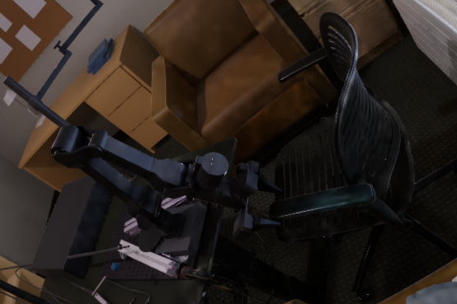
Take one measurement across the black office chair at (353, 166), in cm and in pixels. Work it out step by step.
Actual span ≈ 52.6 cm
Edges: (274, 234), (403, 125)
Span in pixels = √((403 − 274)² + (234 − 125)²) = 169 px
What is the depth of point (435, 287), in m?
0.83
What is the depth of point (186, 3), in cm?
219.5
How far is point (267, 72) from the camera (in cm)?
194.3
